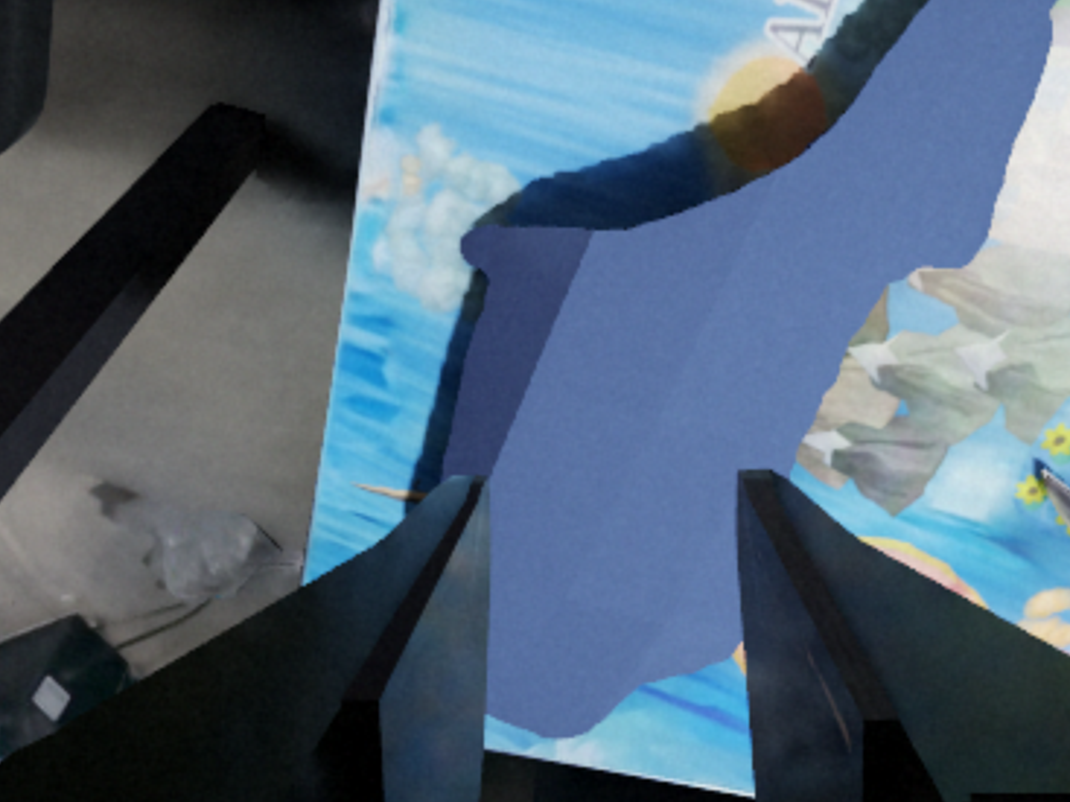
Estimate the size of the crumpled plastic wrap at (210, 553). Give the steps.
Real size ≈ 9.5 cm
Opposite edges: (178, 519), (243, 588)
Size in the image = √((243 - 178)² + (588 - 519)²) = 95 px
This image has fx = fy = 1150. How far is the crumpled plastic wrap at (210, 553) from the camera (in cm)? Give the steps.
Depth = focal length · real size / size in the image = 1150 · 9.5 / 95 = 115.0 cm
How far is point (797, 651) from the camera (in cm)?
10.8
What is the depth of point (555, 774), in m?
0.87
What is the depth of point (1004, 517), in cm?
40.8
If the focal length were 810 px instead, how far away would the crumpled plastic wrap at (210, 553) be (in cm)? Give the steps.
Depth = focal length · real size / size in the image = 810 · 9.5 / 95 = 81.0 cm
